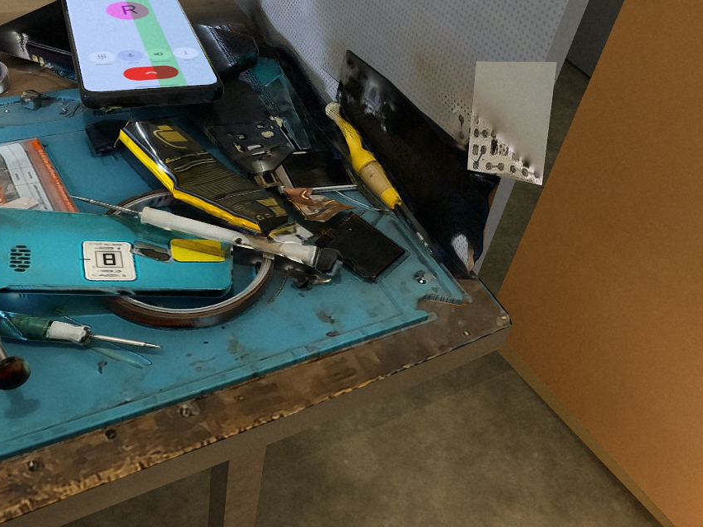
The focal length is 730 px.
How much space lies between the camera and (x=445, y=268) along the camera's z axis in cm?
38.4

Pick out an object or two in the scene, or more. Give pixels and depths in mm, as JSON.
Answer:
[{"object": "turquoise phone back cover", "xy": [21, 253], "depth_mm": 320}, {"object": "black flat panel", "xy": [363, 243], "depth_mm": 377}, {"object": "smartphone", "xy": [138, 45], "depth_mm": 415}]

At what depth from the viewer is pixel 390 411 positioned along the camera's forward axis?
1.31 m

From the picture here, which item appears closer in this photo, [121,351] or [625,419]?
[121,351]

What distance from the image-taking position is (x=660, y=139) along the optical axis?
3.249ft

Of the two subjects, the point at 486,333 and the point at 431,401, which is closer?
the point at 486,333

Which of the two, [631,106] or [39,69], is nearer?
[39,69]

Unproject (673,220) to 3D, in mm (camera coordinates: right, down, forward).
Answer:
(450, -60, 1007)

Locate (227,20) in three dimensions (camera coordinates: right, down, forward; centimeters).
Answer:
(-9.2, -17.9, 53.6)

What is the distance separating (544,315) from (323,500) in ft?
1.65

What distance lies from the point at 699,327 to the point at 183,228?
89.3 centimetres

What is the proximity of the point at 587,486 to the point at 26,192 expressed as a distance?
3.771ft

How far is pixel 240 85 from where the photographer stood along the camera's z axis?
1.507ft

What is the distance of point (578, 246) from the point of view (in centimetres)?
117.8

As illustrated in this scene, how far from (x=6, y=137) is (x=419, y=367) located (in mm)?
254

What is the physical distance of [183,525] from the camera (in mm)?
1099

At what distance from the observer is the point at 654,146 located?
100.1cm

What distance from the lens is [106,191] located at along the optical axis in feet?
1.24
